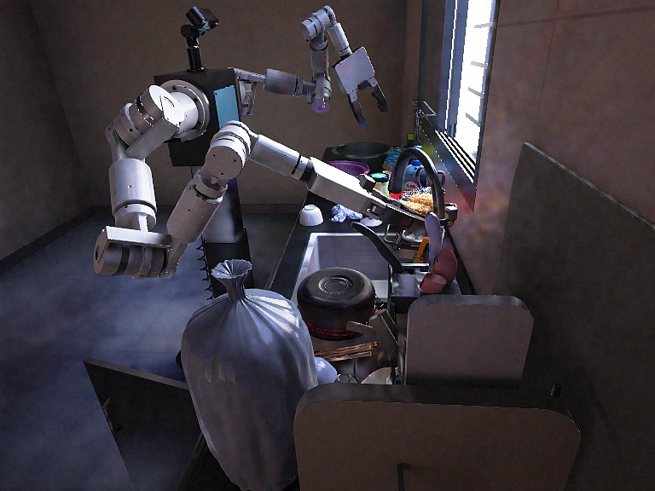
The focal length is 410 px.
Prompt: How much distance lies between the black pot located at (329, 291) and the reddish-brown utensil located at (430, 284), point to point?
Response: 0.439 meters

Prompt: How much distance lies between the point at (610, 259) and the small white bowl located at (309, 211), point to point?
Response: 1.280 meters

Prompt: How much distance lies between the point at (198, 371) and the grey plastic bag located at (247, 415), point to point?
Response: 0.096 meters

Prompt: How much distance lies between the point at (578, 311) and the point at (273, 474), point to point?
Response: 0.503 meters

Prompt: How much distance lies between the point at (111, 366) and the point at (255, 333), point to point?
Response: 0.628 meters

